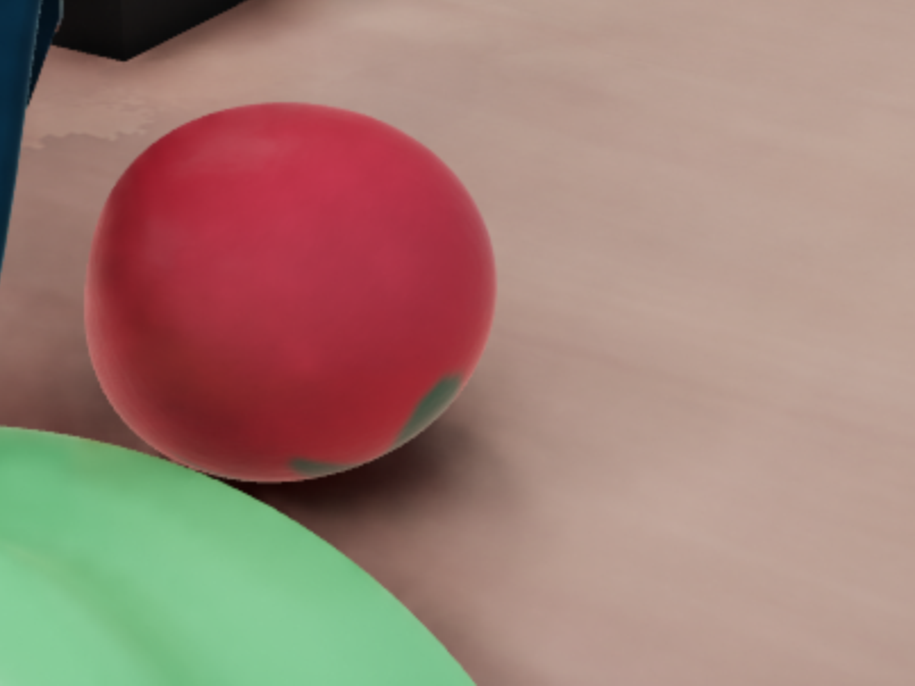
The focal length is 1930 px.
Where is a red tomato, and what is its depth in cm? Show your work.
Pixel: (294, 221)
Edge pixels: (84, 291), (496, 291)
Apparent span = 496 − 84 = 412 px
Physical span ≈ 4.9 cm
Distance = focal length × physical span / apparent span = 1930 × 4.9 / 412 = 23.0 cm
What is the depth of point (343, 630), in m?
0.187
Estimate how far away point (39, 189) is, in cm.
32.6
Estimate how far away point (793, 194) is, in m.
0.321
